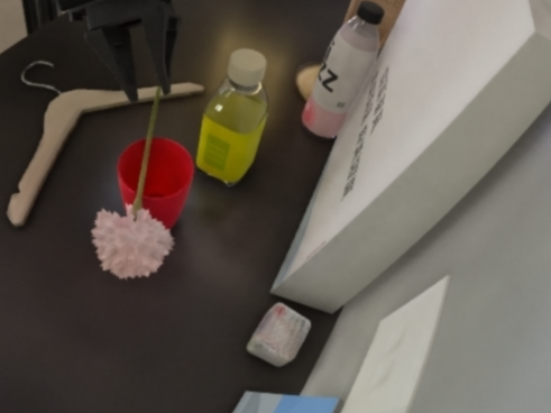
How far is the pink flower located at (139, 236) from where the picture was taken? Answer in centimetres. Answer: About 31.8 centimeters
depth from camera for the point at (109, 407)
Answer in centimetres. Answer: About 33.4 centimeters
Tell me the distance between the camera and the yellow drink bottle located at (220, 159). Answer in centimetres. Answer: About 45.5 centimeters
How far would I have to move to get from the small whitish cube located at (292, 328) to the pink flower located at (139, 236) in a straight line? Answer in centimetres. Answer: About 16.4 centimeters
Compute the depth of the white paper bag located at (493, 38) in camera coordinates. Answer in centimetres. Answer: About 18.6 centimeters
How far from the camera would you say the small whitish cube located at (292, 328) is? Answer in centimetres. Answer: About 38.2 centimeters
